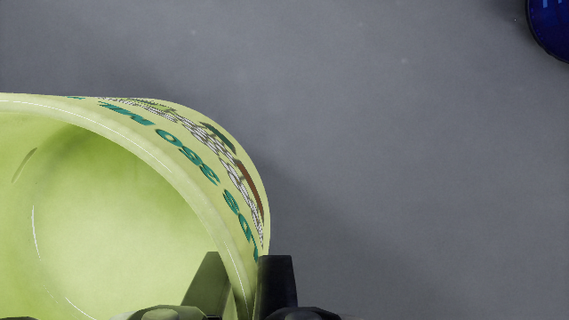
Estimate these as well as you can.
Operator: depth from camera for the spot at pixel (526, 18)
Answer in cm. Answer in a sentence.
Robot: Measured from the camera, the spot at pixel (526, 18) is 24.3 cm away.
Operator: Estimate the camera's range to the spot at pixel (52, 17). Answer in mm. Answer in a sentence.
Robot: Seen from the camera, the spot at pixel (52, 17) lies at a depth of 244 mm.
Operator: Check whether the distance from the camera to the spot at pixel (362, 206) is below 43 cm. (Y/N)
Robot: Y.
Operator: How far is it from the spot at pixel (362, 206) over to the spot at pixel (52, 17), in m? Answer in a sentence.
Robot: The segment joining the spot at pixel (362, 206) and the spot at pixel (52, 17) has a length of 0.156 m.
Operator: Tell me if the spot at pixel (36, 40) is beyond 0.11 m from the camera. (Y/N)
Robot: Y.
